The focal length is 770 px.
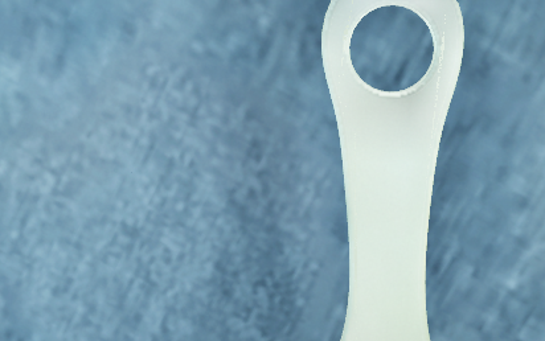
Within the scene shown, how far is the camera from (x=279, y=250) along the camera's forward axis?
223mm

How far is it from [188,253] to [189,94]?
0.05 m

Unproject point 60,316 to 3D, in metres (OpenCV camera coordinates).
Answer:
(-0.062, 0.044, 0.232)

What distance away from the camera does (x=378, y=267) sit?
16.5cm

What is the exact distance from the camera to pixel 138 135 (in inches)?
8.79

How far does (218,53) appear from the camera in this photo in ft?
0.72

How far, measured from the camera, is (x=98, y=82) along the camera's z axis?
0.730ft

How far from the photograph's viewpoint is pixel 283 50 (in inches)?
8.52

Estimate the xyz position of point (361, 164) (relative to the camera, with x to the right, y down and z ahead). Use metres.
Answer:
(0.019, -0.001, 0.163)

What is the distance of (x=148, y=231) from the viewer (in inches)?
8.92

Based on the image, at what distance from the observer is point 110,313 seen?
0.757 ft

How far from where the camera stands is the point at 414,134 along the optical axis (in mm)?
161

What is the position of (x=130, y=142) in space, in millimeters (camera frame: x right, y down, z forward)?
(-40, -8, 224)

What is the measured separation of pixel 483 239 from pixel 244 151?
0.241 ft
